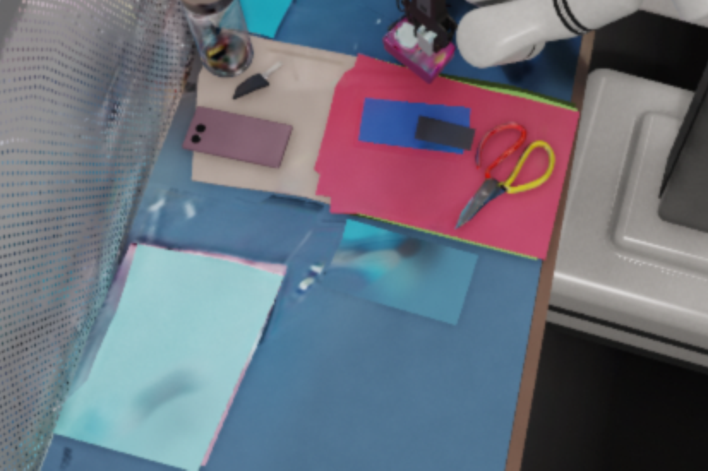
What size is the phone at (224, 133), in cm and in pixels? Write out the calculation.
Actual size ≈ 14.6 cm
Opposite edges: (188, 126), (286, 147)
Size in the image = √((286 - 188)² + (147 - 126)²) = 100 px
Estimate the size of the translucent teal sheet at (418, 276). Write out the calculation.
Actual size ≈ 19.4 cm
Opposite edges: (336, 252), (467, 290)
Size in the image = √((467 - 336)² + (290 - 252)²) = 136 px
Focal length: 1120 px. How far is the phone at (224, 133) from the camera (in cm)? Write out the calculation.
Depth = focal length × actual size / size in the image = 1120 × 14.6 / 100 = 163.5 cm
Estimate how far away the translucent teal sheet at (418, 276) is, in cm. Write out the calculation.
Depth = focal length × actual size / size in the image = 1120 × 19.4 / 136 = 159.8 cm
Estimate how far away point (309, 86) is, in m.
1.70
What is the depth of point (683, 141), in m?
1.89
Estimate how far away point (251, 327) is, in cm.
151.2
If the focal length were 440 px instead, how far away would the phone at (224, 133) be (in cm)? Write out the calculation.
Depth = focal length × actual size / size in the image = 440 × 14.6 / 100 = 64.2 cm
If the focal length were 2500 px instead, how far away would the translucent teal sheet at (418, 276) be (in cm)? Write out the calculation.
Depth = focal length × actual size / size in the image = 2500 × 19.4 / 136 = 356.6 cm
